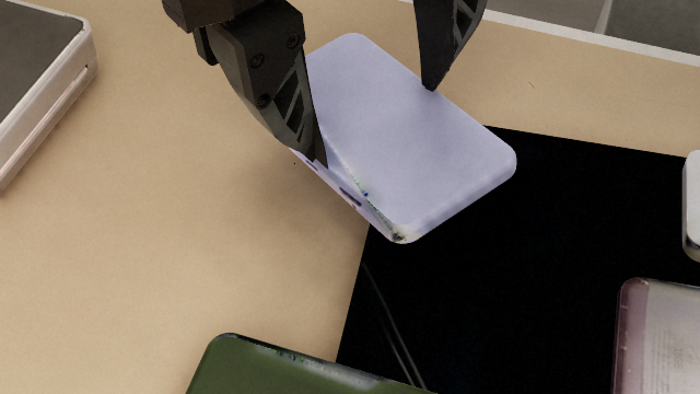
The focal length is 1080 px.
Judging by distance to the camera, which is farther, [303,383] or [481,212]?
[481,212]

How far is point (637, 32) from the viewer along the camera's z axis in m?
0.64

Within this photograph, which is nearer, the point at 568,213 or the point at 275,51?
the point at 275,51

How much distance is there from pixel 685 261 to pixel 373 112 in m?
0.14

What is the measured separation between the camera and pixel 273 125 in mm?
407

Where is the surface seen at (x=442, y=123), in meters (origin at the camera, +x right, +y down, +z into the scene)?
(0.039, -0.031, 0.454)

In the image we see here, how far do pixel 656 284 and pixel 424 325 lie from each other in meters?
0.09

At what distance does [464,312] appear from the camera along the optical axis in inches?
16.76

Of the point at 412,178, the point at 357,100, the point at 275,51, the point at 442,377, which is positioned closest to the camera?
the point at 275,51

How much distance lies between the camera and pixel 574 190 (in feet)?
1.54

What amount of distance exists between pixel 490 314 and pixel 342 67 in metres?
0.13

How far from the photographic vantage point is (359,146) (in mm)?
450

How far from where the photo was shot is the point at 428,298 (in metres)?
0.43

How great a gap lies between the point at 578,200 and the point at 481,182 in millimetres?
58

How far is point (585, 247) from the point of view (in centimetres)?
44.8

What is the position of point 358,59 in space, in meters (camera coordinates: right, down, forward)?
(0.004, -0.062, 0.487)

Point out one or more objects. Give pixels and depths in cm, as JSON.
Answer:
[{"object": "lavender slab", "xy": [433, 154], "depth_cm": 44.2}]

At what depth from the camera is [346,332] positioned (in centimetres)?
41.9
